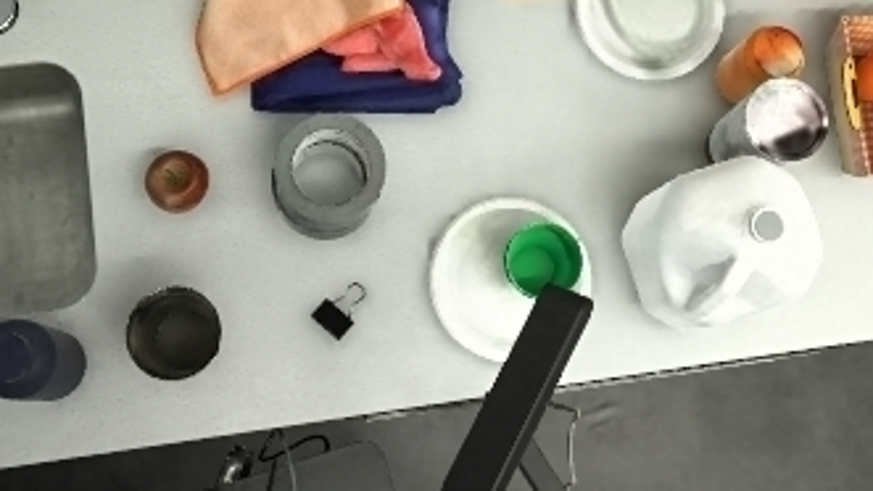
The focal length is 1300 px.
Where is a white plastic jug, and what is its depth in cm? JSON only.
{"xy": [684, 265], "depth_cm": 128.3}
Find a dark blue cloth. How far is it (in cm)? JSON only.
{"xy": [301, 80], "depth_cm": 140.9}
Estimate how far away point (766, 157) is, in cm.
131.1
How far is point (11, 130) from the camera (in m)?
1.529
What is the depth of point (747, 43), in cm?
138.5
